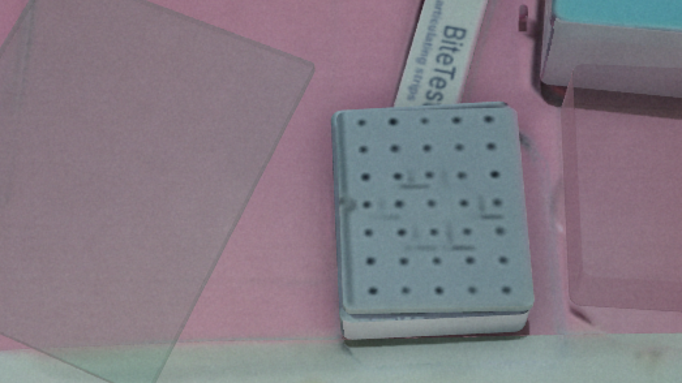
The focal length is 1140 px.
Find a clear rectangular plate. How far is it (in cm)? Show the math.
Pixel: (140, 190)
Edges: (5, 337), (172, 10)
Apparent size = sqrt((172 - 5)^2 + (337 - 10)^2) = 367 px
Real size: about 11.1 cm
Depth = focal length * real size / apparent size = 1140 * 11.1 / 367 = 34.5 cm
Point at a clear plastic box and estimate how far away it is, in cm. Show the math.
Pixel: (674, 173)
Edges: (667, 68), (678, 311)
Apparent size = sqrt((678 - 667)^2 + (311 - 68)^2) = 243 px
Real size: about 6.6 cm
Depth = focal length * real size / apparent size = 1140 * 6.6 / 243 = 31.0 cm
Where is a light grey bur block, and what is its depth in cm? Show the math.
Pixel: (399, 263)
Edges: (425, 105), (438, 336)
Apparent size = sqrt((438 - 425)^2 + (336 - 105)^2) = 231 px
Real size: about 6.4 cm
Depth = focal length * real size / apparent size = 1140 * 6.4 / 231 = 31.6 cm
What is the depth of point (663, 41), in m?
0.301
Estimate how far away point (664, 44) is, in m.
0.304
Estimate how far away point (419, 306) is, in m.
0.296
